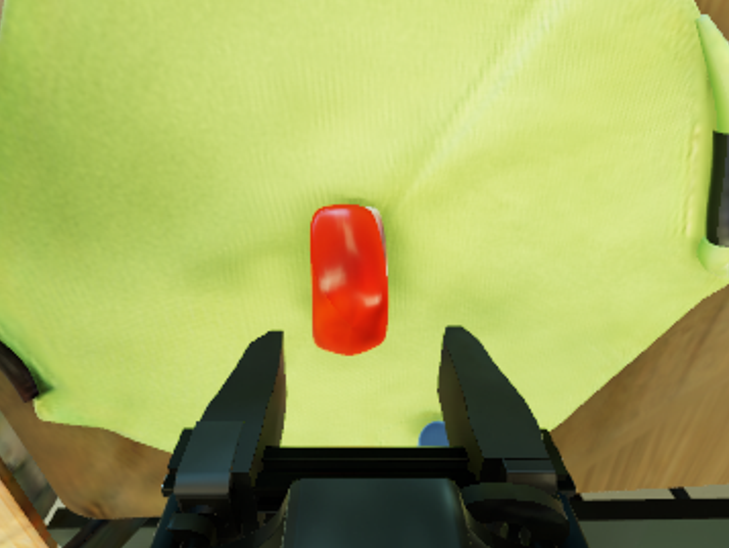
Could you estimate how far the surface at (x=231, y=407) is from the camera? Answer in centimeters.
11.1 centimetres.

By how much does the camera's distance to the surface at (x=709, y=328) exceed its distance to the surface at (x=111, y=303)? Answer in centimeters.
3.2 centimetres.

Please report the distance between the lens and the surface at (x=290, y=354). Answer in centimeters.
19.5 centimetres.

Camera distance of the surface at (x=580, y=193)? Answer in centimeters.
15.0 centimetres.

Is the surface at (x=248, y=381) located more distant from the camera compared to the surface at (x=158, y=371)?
No.

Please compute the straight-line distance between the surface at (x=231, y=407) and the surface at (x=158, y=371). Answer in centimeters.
10.8 centimetres.

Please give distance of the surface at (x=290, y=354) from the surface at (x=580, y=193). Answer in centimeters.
14.4 centimetres.

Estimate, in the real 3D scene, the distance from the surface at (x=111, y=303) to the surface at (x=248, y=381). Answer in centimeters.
9.2 centimetres.

